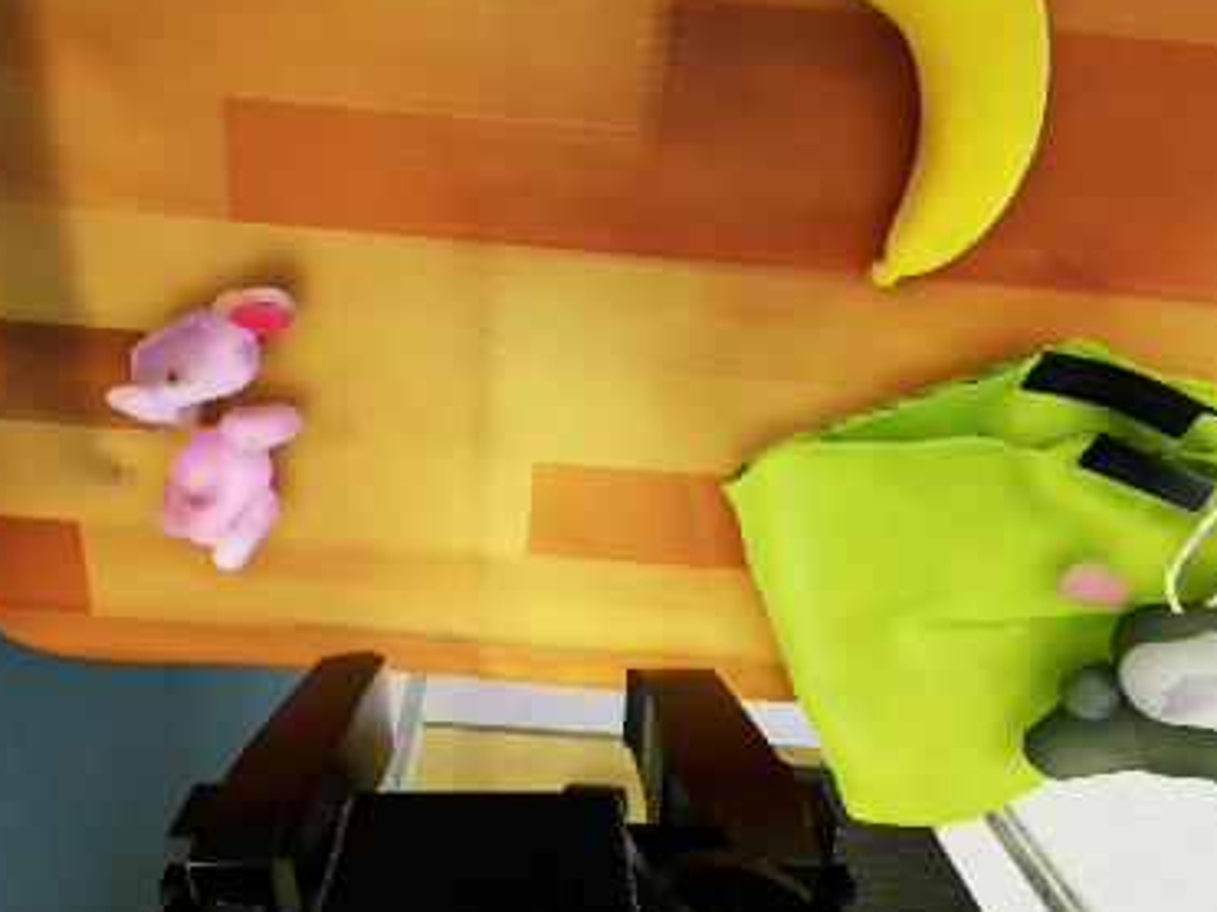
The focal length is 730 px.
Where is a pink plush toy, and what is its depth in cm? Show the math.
Pixel: (227, 480)
Edges: (203, 544), (253, 406)
Size in pixels = √((253 - 203)² + (544 - 406)²) = 147 px
Physical size ≈ 3.9 cm
Distance = focal length × physical size / size in pixels = 730 × 3.9 / 147 = 19.4 cm
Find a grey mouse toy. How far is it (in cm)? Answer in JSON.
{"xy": [1208, 667], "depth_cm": 17.8}
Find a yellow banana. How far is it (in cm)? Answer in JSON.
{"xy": [966, 14], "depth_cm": 14.7}
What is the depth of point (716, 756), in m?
0.115
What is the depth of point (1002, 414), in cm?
19.3
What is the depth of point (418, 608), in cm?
22.3
